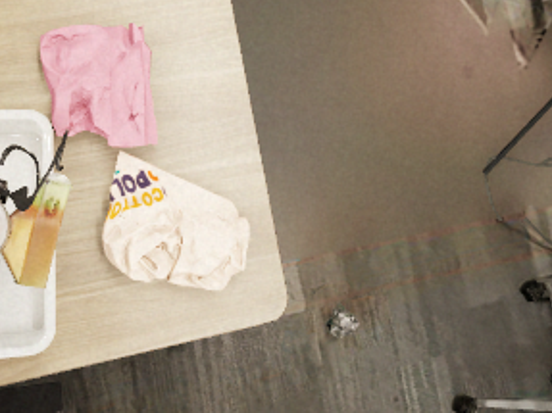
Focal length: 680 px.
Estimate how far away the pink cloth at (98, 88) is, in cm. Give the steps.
Actual size ≈ 18.3 cm
Edge pixels: (94, 25), (101, 135)
Size in the image = √((101 − 94)² + (135 − 25)²) = 110 px
Depth = focal length × actual size ÷ size in the image = 680 × 18.3 ÷ 110 = 113.1 cm
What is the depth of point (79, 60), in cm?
109.8
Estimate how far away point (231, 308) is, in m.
1.145
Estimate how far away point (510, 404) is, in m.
1.872
